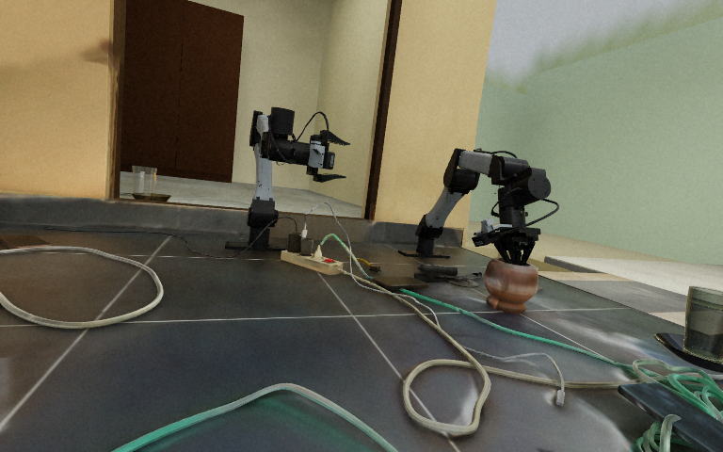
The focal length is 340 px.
(1) How much more distant from the viewpoint is the clear container at [145, 181] than the cream power strip at [315, 265]? A rough figure will do.
Solution: 46 centimetres
(2) Could you estimate how far the brown pot at [517, 285] is from the camera? A rough figure will do.
Solution: 74 centimetres
(3) Work out how far the tangled green cord at [705, 390] is from the camera's viewpoint. A rough figure will do.
Solution: 48 centimetres
(4) The off-white cord at [99, 322] is how far from the camera? A rough figure will do.
Solution: 49 centimetres
(5) The long green cord at [170, 428] — depth? A rough figure will do.
Solution: 31 centimetres
